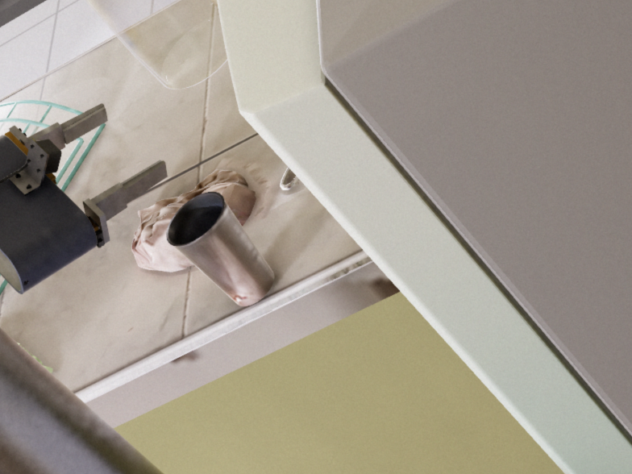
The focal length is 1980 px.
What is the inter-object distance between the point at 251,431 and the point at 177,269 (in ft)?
0.983

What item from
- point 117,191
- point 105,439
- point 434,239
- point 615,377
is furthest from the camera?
point 117,191

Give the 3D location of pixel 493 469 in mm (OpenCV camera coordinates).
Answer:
(201, 263, 2239)

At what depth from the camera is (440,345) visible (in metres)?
2.104

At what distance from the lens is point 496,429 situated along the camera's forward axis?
219.3 centimetres

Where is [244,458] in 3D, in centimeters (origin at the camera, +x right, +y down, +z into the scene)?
(-8.1, 25.0, 223.3)

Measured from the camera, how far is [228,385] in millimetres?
2152

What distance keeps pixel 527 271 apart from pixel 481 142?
0.277ft

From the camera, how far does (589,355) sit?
99.4 centimetres

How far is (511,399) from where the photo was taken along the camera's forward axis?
3.331ft

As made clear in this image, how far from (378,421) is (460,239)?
1.258 meters

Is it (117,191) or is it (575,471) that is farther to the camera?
(117,191)

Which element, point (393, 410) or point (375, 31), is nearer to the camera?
point (375, 31)

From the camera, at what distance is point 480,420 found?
85.95 inches

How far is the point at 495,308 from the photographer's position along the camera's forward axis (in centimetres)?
97.3

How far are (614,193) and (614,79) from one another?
2.62 inches

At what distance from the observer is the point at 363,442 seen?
221.2 centimetres
